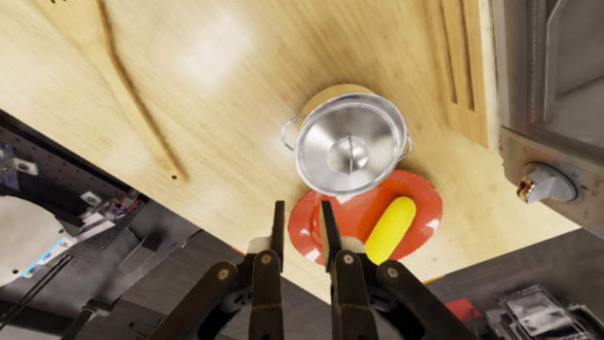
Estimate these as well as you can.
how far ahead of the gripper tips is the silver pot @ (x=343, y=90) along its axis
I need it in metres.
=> Roughly 0.112 m
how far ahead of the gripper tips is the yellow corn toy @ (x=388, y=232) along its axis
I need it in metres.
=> Roughly 0.119 m
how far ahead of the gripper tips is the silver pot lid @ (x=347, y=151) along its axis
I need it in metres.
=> Roughly 0.094 m
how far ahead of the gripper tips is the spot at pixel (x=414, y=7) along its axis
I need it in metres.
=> Roughly 0.144 m
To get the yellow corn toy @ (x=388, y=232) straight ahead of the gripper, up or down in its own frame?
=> Down
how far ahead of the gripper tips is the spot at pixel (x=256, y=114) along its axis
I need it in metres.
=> Roughly 0.149 m
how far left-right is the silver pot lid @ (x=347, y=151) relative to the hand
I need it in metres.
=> 0.055 m to the right
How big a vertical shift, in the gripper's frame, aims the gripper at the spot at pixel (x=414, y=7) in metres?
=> 0.135 m up
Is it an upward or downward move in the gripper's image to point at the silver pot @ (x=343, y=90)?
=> Up
